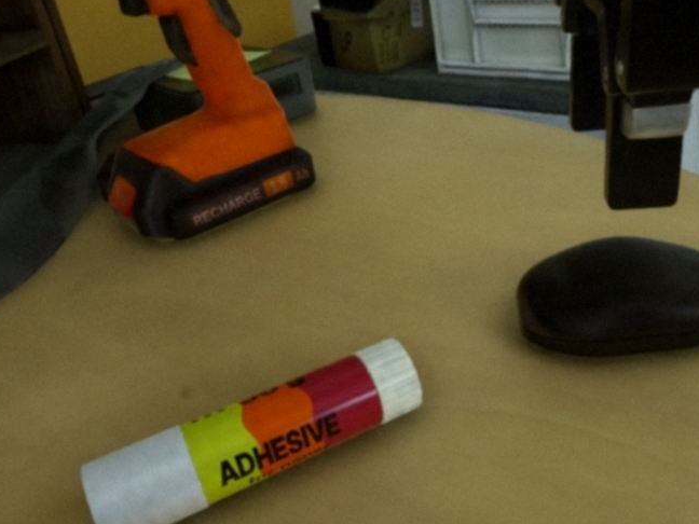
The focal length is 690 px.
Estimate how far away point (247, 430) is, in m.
0.231
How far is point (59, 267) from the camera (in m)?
0.398
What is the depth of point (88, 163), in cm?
49.0
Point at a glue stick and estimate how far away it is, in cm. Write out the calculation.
Pixel: (261, 451)
Opposite edges: (194, 465), (416, 372)
Span in the image = √((416 - 194)² + (465 - 372)²) = 241 px
Real span ≈ 8.1 cm
Distance from the camera = focal length × real span / span in the image = 690 × 8.1 / 241 = 23.2 cm
